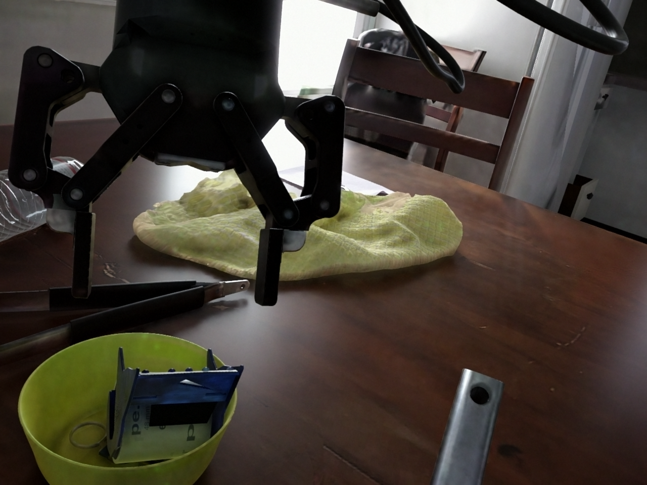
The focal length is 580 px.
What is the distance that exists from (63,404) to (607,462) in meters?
0.383

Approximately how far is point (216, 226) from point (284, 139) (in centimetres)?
56.1

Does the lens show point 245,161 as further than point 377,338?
No

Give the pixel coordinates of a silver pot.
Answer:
[471, 446]

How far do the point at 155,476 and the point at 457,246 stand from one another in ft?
1.708

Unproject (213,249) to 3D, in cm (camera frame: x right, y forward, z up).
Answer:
(-11.7, 61.4, -0.8)

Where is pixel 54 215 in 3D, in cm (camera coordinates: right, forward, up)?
(-11.5, 24.6, 1.2)

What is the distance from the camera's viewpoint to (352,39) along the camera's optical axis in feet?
4.185

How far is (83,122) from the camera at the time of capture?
3.307 ft

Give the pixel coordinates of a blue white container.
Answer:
(139,411)

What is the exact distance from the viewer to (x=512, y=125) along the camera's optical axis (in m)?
1.197

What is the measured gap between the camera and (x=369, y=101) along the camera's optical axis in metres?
2.103

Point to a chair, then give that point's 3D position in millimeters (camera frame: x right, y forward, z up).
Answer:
(500, 100), at (371, 1213, 298)

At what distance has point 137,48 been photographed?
0.251 meters

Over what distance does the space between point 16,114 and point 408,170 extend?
911 mm

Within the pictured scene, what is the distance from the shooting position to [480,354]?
0.534m

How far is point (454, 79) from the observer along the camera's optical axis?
27.5 cm

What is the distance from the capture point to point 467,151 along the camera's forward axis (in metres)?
1.250

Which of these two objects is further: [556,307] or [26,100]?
[556,307]

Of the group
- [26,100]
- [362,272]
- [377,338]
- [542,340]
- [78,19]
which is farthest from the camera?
[78,19]
